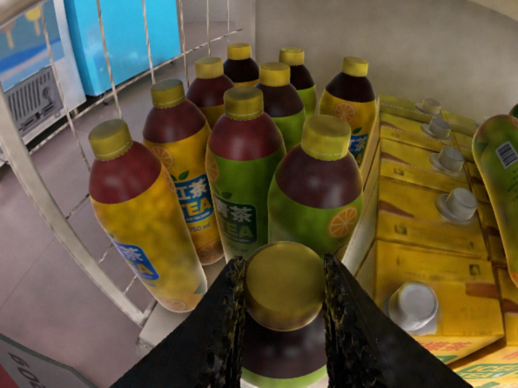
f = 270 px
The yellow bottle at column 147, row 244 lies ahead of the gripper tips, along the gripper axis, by seven centimetres.
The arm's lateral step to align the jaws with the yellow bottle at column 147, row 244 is eleven centimetres left.
